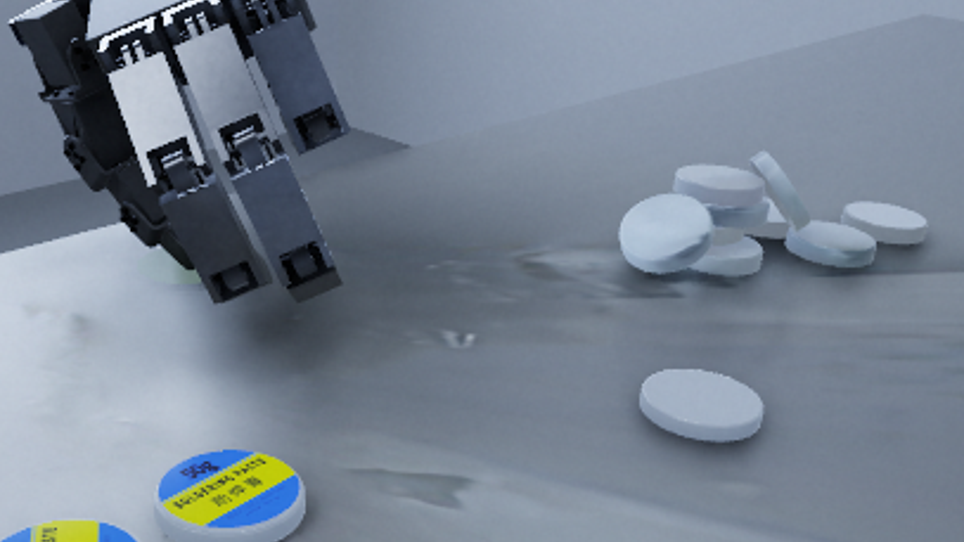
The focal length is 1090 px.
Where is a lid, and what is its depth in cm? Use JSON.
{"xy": [887, 218], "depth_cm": 69.5}
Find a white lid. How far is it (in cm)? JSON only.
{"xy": [735, 417], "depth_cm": 45.4}
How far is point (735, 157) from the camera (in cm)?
83.3
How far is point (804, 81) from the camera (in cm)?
110.0
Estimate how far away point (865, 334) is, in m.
0.558
